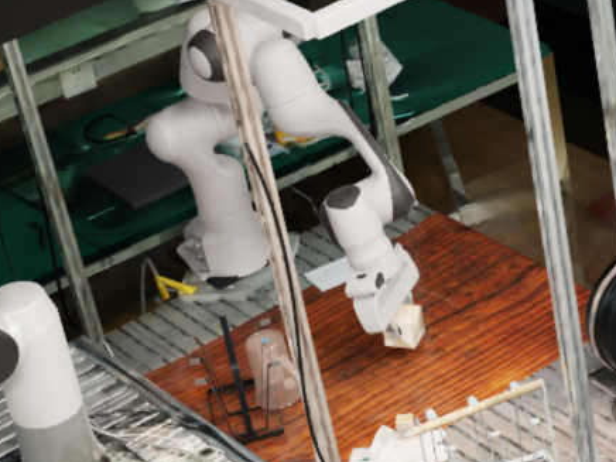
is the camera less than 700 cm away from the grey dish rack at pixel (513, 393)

Yes

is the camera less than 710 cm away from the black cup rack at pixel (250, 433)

Yes

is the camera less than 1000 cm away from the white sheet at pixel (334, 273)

Yes

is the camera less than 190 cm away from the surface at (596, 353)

No

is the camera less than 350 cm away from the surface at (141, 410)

No

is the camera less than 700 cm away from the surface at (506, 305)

Yes

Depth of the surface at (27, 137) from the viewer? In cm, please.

Roughly 447 cm from the viewpoint.

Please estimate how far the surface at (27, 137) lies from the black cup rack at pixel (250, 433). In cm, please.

It comes to 71 cm.

